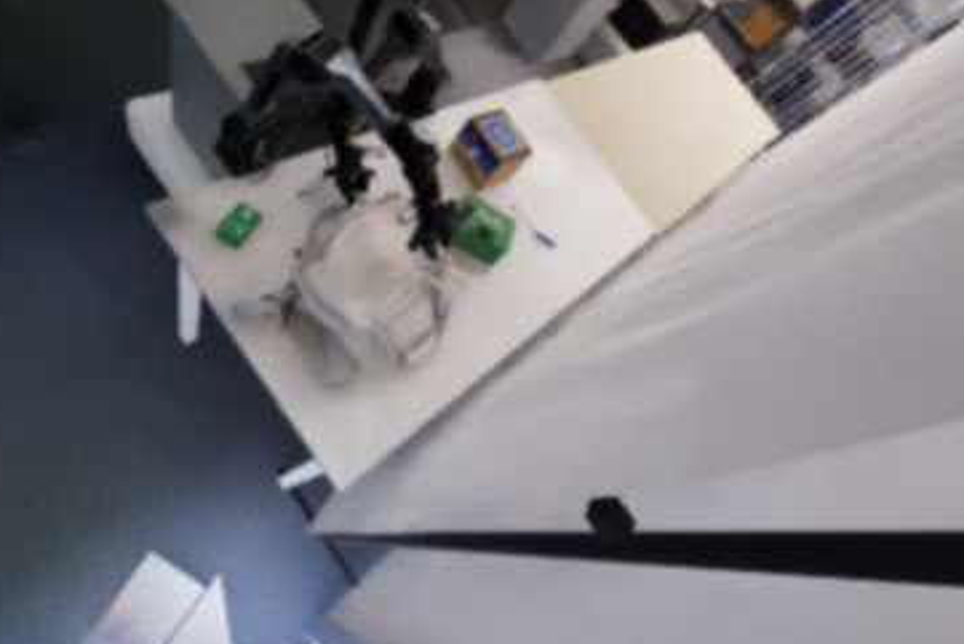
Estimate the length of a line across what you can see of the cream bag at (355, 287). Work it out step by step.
Real size ≈ 40.1 cm
Endpoints: (307, 241), (426, 357)
Apparent size = sqrt((426 - 307)^2 + (357 - 241)^2) = 166 px
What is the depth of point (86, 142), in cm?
180.1
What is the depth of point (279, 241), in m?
1.154
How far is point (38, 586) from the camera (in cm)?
130.6
